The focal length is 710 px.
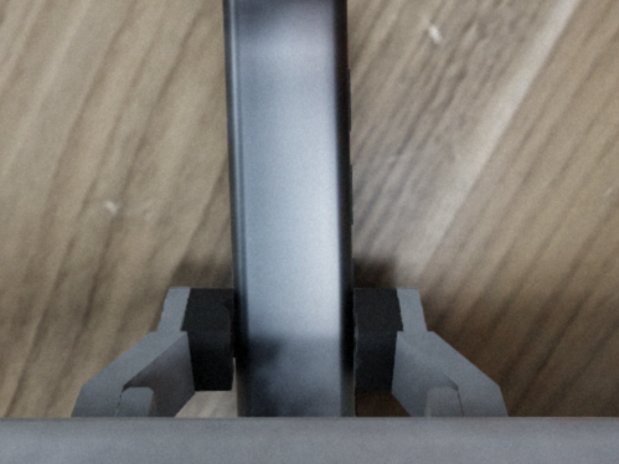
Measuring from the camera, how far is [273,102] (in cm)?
15.5

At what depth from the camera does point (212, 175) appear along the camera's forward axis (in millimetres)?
182

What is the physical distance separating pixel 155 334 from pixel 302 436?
47 millimetres

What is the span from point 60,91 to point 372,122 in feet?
0.26

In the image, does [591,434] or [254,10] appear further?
[254,10]

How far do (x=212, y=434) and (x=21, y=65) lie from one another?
11.5 cm

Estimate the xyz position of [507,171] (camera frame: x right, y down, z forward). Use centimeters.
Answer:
(5.1, -1.5, 18.3)

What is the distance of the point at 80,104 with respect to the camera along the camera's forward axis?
0.18 meters

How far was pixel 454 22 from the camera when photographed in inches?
7.06

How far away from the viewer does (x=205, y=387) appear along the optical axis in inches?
6.12

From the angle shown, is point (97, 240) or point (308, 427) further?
point (97, 240)

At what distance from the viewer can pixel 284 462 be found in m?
0.11

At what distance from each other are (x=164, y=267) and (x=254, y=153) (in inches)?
1.85

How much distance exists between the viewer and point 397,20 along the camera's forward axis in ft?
0.59

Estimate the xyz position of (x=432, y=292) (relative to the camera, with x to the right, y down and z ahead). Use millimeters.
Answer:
(32, 16, 186)

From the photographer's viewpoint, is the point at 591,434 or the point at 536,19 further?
the point at 536,19

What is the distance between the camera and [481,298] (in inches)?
7.35

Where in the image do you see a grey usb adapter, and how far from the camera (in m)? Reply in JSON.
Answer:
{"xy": [287, 328], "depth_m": 0.159}
